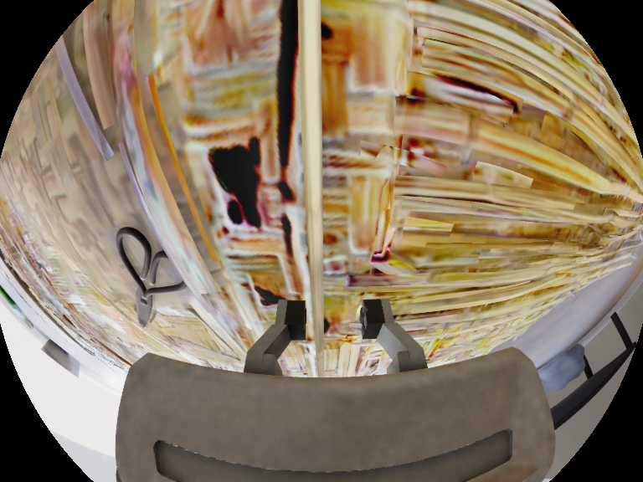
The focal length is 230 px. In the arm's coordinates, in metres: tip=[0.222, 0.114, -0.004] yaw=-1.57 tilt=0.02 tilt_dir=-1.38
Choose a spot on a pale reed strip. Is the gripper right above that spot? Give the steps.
Pale reed strip: pixel (315, 169)
Going straight down, the gripper lands at: (331, 268)
Error right in the picture ~ -0.010 m
Error up in the picture ~ 0.074 m
Picture right, in the arm's axes = (cos(yaw), sin(yaw)) = (cos(-1.57), sin(-1.57)) = (0.001, -1.000)
Picture up, in the arm's axes = (-sin(yaw), cos(yaw)) = (1.000, 0.001)
Move = error right * picture right + error up * picture up = -0.010 * (0.001, -1.000) + 0.074 * (1.000, 0.001) = (0.074, 0.010) m
Goal = tip + move = (0.222, 0.114) + (0.074, 0.010) = (0.296, 0.124) m
Length of the move = sqrt(0.074**2 + 0.010**2) = 0.075 m
Lined up (within 0.02 m)? 0.075 >= 0.02, so no
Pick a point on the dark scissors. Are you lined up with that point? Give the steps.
Dark scissors: pixel (145, 302)
Going straight down, the gripper lands at: (331, 268)
Error right in the picture ~ -0.176 m
Error up in the picture ~ -0.045 m
Picture right, in the arm's axes = (cos(yaw), sin(yaw)) = (cos(-1.57), sin(-1.57)) = (0.001, -1.000)
Picture up, in the arm's axes = (-sin(yaw), cos(yaw)) = (1.000, 0.001)
Move = error right * picture right + error up * picture up = -0.176 * (0.001, -1.000) + (-0.045) * (1.000, 0.001) = (-0.045, 0.176) m
Goal = tip + move = (0.222, 0.114) + (-0.045, 0.176) = (0.177, 0.290) m
Length of the move = sqrt((-0.045)**2 + 0.176**2) = 0.182 m
Lined up (within 0.02 m)? 0.182 >= 0.02, so no
